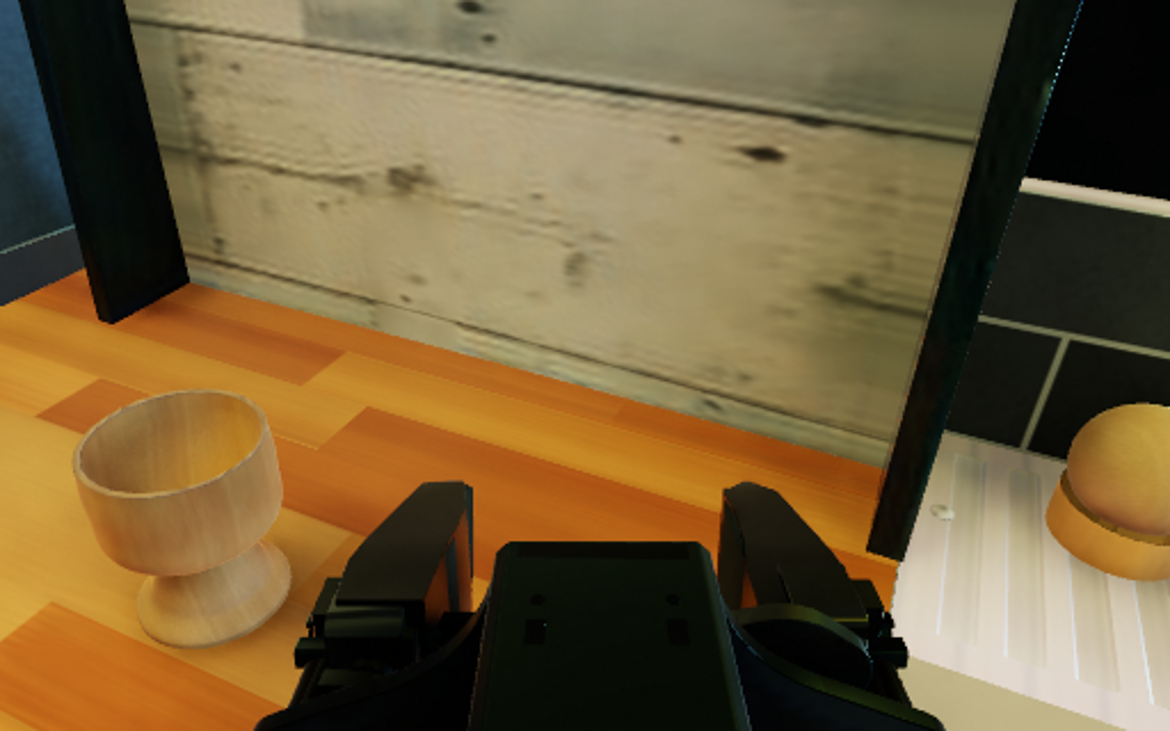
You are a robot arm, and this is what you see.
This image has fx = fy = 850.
Prompt: How far does the wooden egg cup seen at (193, 519) extend at its longest (mm)?
Response: 70mm

Prompt: If I'm looking through this camera, how far away is the wooden egg cup seen at (193, 519) (mm)?
Response: 205mm

